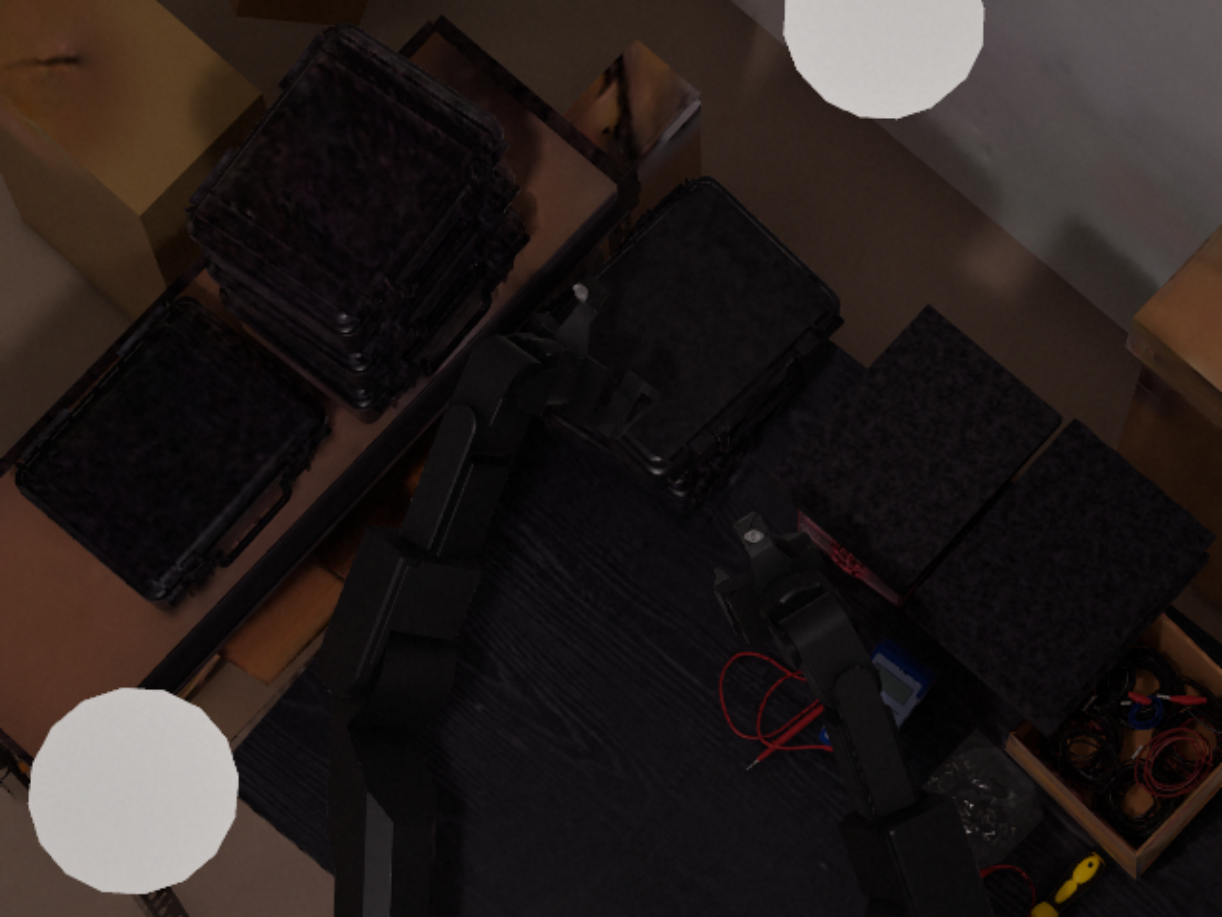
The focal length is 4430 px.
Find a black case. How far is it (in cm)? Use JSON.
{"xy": [186, 417], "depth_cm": 457.4}
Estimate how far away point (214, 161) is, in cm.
507.4
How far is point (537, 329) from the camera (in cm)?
439.1
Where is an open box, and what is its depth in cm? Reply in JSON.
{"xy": [1018, 744], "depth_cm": 454.5}
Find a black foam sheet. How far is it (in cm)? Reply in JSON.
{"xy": [892, 457], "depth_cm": 458.1}
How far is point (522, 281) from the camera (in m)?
4.736
